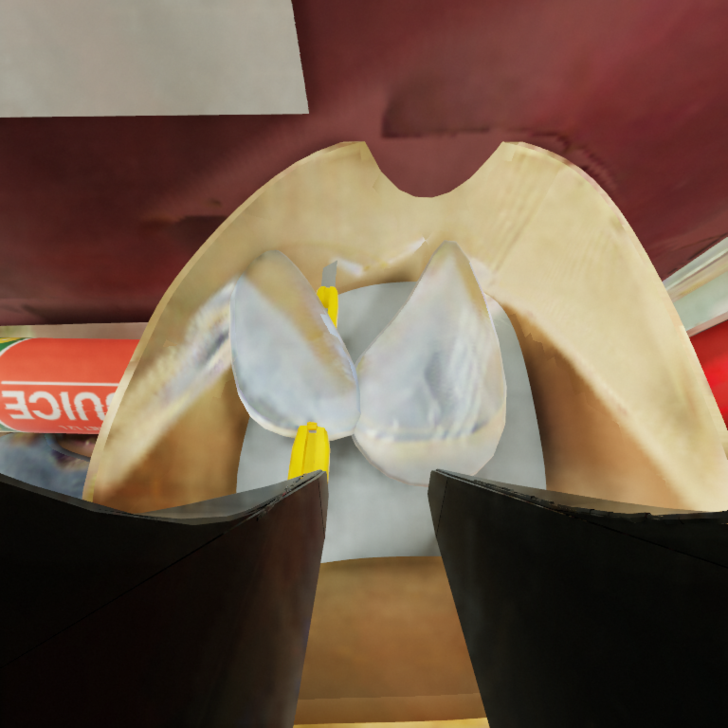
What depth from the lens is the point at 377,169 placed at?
7.52 inches

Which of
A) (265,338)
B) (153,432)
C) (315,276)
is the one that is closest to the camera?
(153,432)

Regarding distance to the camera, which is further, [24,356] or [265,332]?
[24,356]

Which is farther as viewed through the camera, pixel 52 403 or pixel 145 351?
pixel 52 403

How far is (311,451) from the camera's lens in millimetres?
159

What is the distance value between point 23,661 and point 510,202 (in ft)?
0.82

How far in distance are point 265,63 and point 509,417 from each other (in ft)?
0.82

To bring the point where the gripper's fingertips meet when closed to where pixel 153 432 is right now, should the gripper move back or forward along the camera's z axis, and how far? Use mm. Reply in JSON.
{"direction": "forward", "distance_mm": 47}

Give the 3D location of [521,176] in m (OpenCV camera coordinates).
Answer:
(0.096, -0.114, 0.187)

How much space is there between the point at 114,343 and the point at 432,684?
314 millimetres

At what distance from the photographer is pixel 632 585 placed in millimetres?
27

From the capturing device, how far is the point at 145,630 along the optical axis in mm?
20

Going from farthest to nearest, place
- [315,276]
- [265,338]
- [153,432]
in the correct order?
[315,276] → [265,338] → [153,432]

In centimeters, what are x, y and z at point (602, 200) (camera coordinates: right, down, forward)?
(12.4, -8.5, 16.0)

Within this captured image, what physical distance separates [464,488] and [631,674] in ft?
0.13

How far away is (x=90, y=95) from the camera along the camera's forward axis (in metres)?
0.15

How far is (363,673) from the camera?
0.347 ft

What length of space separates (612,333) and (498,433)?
0.08m

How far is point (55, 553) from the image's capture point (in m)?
0.01

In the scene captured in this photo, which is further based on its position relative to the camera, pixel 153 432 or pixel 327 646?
pixel 153 432

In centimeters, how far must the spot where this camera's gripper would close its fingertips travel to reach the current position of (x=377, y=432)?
6.6

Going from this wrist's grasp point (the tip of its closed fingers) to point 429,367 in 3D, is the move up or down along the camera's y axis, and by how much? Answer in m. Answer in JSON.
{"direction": "up", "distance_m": 0.029}

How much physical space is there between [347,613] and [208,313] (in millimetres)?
168

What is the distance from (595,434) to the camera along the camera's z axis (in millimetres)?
176

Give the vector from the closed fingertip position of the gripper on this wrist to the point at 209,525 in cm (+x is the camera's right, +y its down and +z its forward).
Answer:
(-1.8, -1.7, -6.7)

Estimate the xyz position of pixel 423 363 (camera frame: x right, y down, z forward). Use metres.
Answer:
(0.033, 0.000, 0.169)

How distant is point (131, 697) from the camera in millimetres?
19
